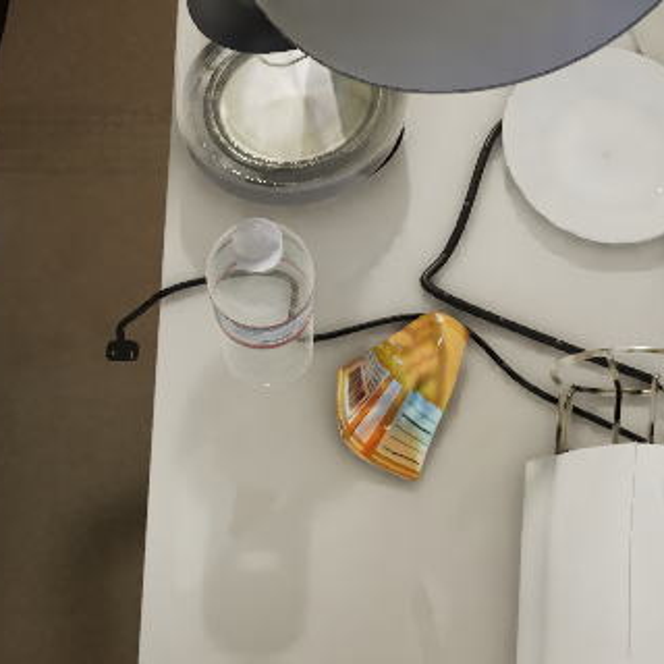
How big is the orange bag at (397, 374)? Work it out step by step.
Actual size ≈ 11.0 cm
Edges: (364, 458), (422, 315)
Size in pixels = sqrt((422 - 364)^2 + (458 - 315)^2) = 154 px
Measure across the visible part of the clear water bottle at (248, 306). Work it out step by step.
Actual size ≈ 6.1 cm
Edges: (211, 306), (313, 306)
Size in pixels = 313 - 211 = 102 px
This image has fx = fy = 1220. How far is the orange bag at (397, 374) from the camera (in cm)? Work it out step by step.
Distance from the camera = focal length * actual size / size in pixels = 1220 * 11.0 / 154 = 87.1 cm
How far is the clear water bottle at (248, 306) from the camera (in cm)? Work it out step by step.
Distance from the camera = focal length * actual size / size in pixels = 1220 * 6.1 / 102 = 73.0 cm
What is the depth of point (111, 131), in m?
1.72
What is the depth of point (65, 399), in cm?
158.4
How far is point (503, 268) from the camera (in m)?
0.92
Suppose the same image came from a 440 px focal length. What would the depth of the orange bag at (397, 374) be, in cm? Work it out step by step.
Distance from the camera = focal length * actual size / size in pixels = 440 * 11.0 / 154 = 31.4 cm
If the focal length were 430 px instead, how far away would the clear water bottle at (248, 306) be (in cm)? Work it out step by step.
Distance from the camera = focal length * actual size / size in pixels = 430 * 6.1 / 102 = 25.7 cm
